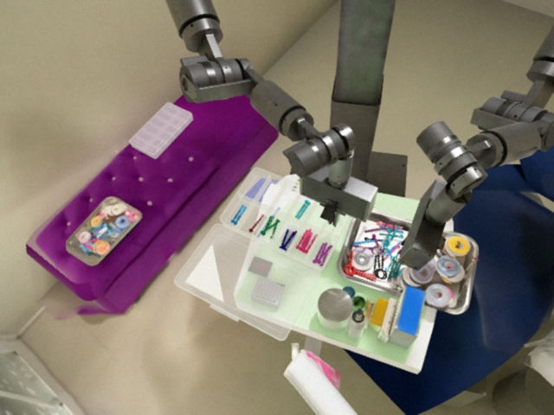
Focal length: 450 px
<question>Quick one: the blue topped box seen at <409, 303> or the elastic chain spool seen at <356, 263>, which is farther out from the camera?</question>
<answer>The elastic chain spool sits farther back.</answer>
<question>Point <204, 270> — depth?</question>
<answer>I'd say 109 centimetres.</answer>
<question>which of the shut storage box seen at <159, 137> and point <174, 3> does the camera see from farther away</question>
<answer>The shut storage box seen at <159, 137> is more distant.</answer>
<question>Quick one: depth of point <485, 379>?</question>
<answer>160 centimetres, roughly.</answer>
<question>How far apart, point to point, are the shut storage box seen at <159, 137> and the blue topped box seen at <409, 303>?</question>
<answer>It comes to 159 centimetres.</answer>
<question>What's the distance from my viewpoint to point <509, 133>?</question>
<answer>Around 79 centimetres.</answer>
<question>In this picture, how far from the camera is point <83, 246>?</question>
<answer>I'd say 188 centimetres.</answer>
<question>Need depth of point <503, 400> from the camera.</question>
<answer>The depth is 176 centimetres.</answer>
